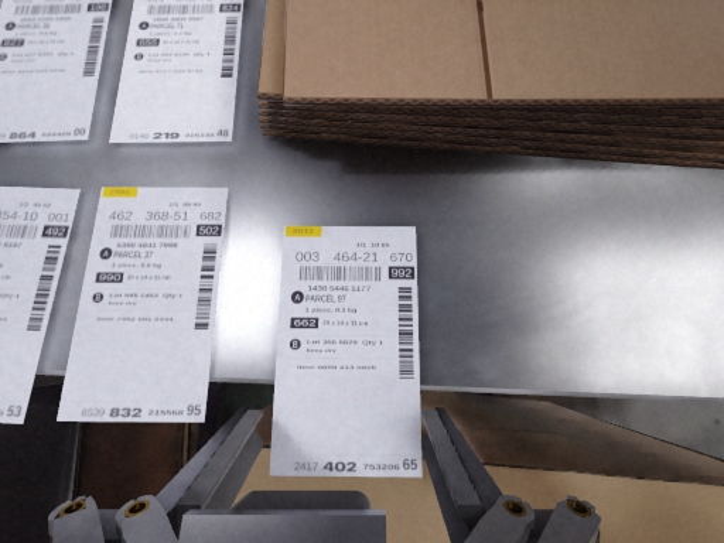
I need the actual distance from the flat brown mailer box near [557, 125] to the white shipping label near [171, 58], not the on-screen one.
Approximately 24.5 cm.

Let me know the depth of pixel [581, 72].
Approximately 14.8 cm.

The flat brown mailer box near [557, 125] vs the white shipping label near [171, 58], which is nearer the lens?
The flat brown mailer box.

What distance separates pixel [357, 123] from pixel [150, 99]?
Approximately 13.9 cm.

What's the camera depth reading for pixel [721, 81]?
Approximately 14.8 cm.

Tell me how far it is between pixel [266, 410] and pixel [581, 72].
Approximately 52.3 cm.

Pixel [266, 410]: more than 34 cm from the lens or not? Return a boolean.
True

